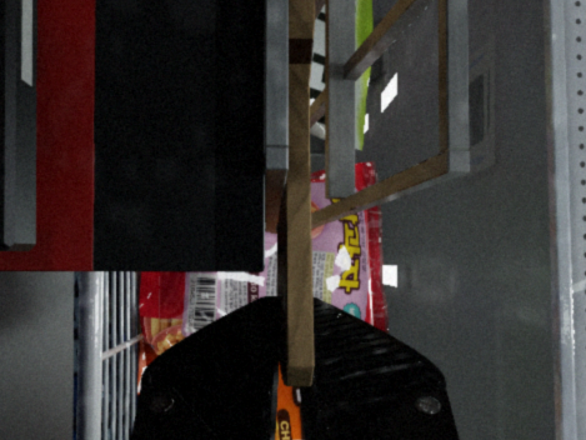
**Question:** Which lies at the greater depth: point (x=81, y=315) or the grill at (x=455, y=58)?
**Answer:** point (x=81, y=315)

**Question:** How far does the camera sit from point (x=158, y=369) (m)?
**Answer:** ~0.143 m

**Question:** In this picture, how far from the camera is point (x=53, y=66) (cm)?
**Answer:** ~12.5 cm

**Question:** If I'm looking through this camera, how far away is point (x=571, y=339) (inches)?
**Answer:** ~24.2 in

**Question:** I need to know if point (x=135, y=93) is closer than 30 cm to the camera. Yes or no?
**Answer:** yes

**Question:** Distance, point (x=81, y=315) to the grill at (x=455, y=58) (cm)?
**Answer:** ~28.3 cm

